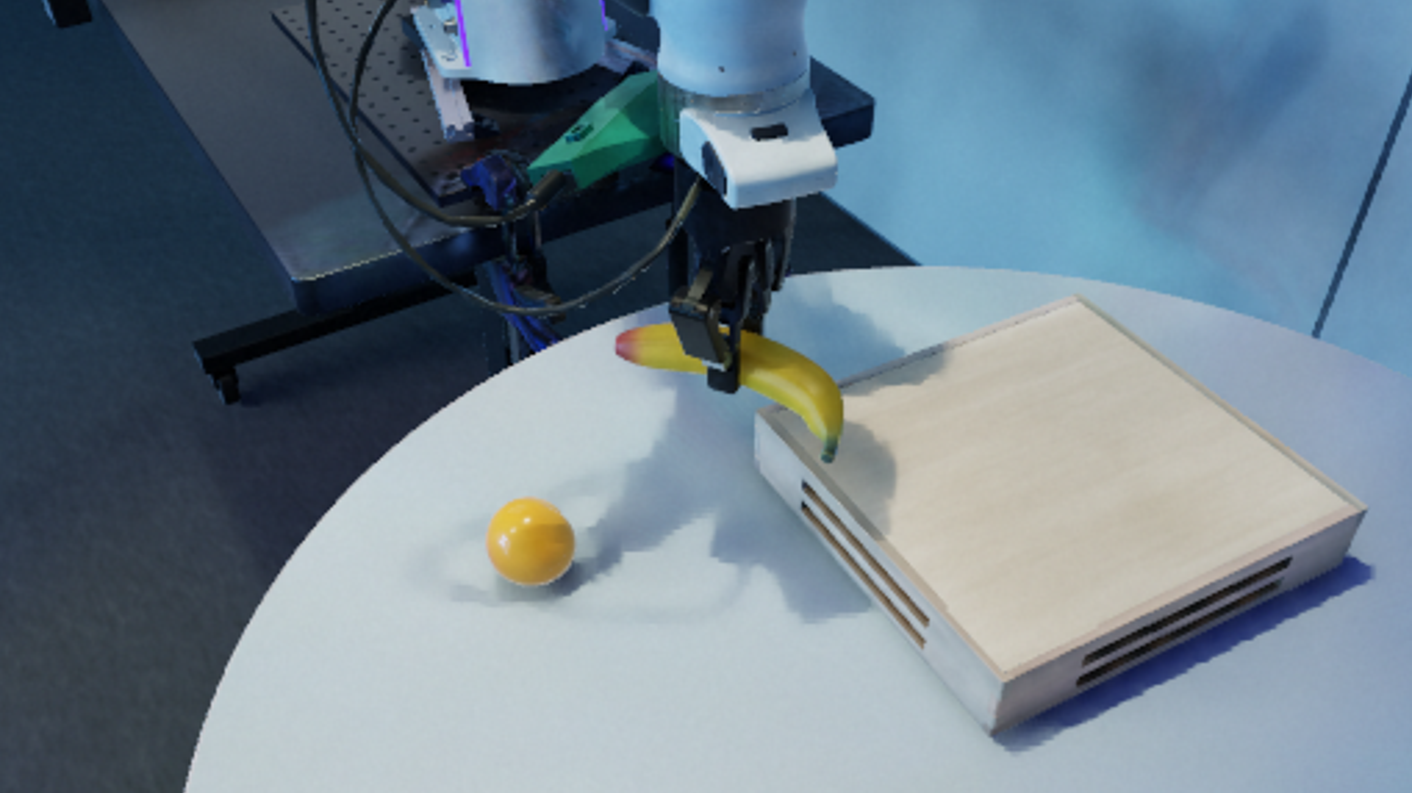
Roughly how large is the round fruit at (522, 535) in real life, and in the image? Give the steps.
Physical size ≈ 6.0 cm
Endpoints: (496, 510), (560, 573)
Size in pixels = √((560 - 496)² + (573 - 510)²) = 90 px
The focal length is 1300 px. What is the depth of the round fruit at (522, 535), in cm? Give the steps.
Distance from the camera = focal length × physical size / size in pixels = 1300 × 6.0 / 90 = 86.7 cm
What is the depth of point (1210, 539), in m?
0.831
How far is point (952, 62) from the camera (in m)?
2.186
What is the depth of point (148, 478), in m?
2.097
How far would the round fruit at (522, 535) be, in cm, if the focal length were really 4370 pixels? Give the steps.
Distance from the camera = focal length × physical size / size in pixels = 4370 × 6.0 / 90 = 291.3 cm
